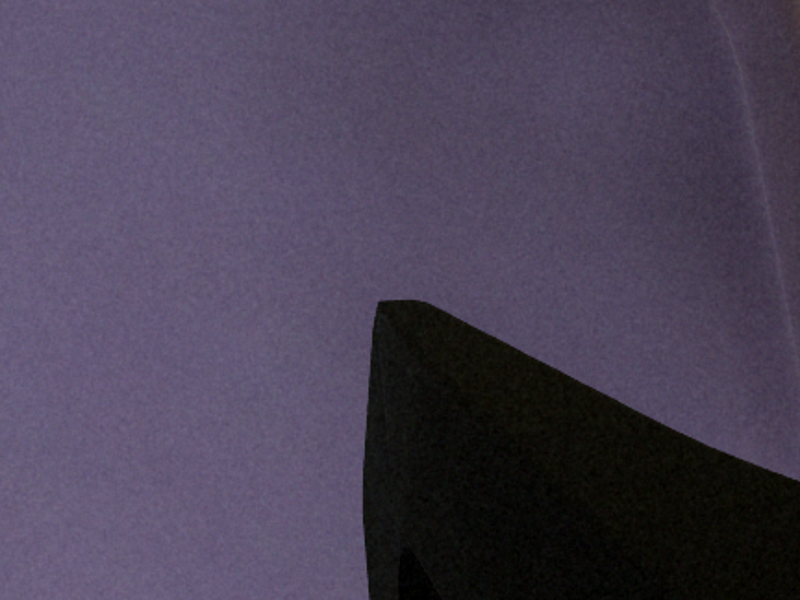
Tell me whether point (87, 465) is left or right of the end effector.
To line up with point (87, 465), the gripper must shift left.

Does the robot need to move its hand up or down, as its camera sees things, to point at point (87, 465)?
Seen from the hand camera, aiming at point (87, 465) calls for a shift down.

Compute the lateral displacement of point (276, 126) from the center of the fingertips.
The side offset from the fingertips to point (276, 126) works out to 0.9 cm right.

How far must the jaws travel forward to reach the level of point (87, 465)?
Projected onto the approach axis, the distance from the fingertips to point (87, 465) comes to 7.6 cm.

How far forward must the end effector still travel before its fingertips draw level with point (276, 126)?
The forward offset of point (276, 126) from the gripper's fingertips along the gripper's pointing direction is 4.8 cm.

